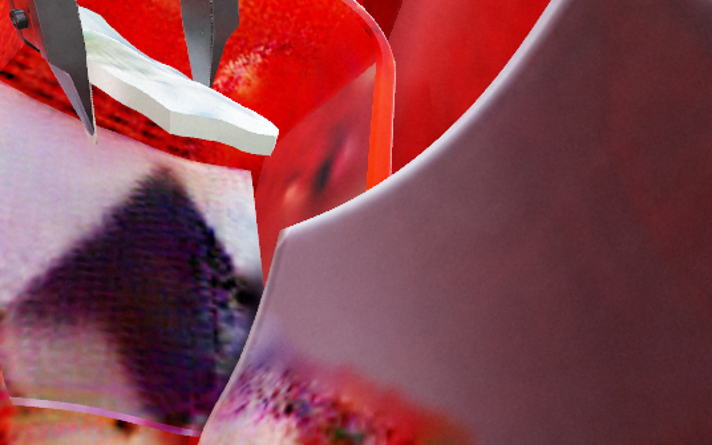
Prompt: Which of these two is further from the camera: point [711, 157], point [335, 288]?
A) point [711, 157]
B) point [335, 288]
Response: B)

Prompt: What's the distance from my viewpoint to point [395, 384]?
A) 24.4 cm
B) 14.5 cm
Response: B)

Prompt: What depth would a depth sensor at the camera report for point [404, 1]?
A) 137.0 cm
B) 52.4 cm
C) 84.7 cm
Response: B)

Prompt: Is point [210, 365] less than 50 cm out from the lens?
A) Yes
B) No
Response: A)

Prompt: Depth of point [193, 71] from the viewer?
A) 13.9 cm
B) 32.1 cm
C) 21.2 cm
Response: C)

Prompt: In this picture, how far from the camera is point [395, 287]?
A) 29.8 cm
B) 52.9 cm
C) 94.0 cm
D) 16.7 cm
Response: D)

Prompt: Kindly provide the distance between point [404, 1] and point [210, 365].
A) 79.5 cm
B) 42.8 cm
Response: B)

